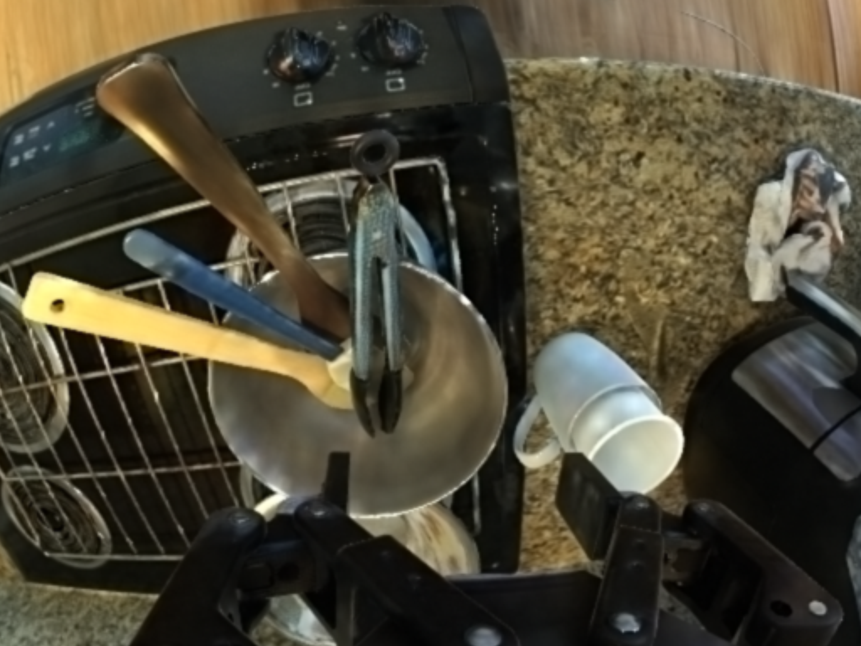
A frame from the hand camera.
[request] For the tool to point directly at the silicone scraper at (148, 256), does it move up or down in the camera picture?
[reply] Up
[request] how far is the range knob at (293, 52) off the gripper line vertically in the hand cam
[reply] 24.2 centimetres up
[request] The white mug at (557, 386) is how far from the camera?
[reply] 39.3 centimetres
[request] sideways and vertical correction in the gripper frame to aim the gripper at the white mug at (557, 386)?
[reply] 12.9 centimetres right / 3.4 centimetres down
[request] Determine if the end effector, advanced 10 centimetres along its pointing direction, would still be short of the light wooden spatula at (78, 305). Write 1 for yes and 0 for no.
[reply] 0
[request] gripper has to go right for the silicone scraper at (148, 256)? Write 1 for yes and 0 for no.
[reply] 0
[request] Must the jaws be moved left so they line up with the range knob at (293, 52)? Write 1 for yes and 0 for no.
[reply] 1
